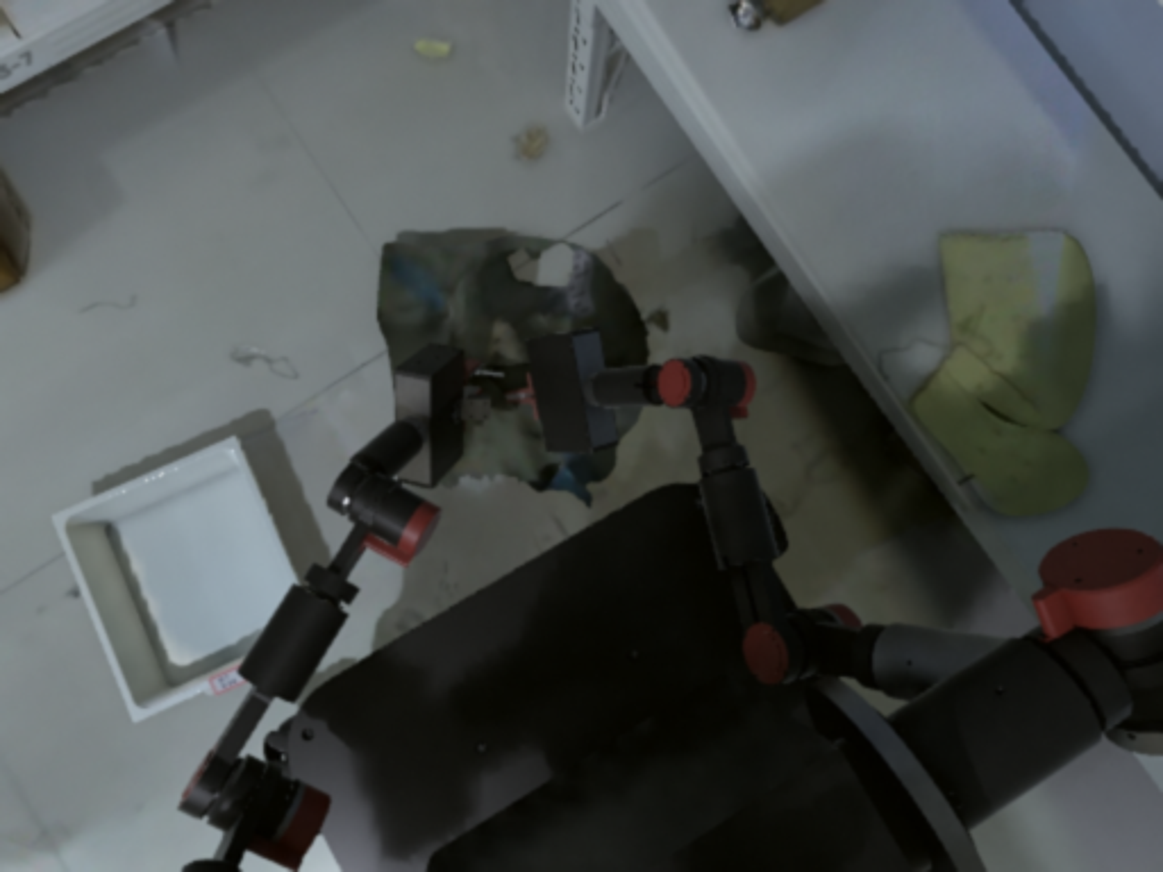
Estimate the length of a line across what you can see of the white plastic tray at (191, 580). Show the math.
Real size ≈ 30.2 cm
Edge pixels: (141, 477), (231, 687)
Apparent size = √((231 − 141)² + (687 − 477)²) = 228 px
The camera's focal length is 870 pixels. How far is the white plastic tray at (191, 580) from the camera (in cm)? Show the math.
Depth = focal length × real size ÷ apparent size = 870 × 30.2 ÷ 228 = 115.2 cm
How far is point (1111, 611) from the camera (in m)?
0.55
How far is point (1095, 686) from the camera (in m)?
0.55
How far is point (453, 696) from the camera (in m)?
0.92
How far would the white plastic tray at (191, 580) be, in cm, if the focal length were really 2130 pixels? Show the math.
Depth = focal length × real size ÷ apparent size = 2130 × 30.2 ÷ 228 = 282.1 cm
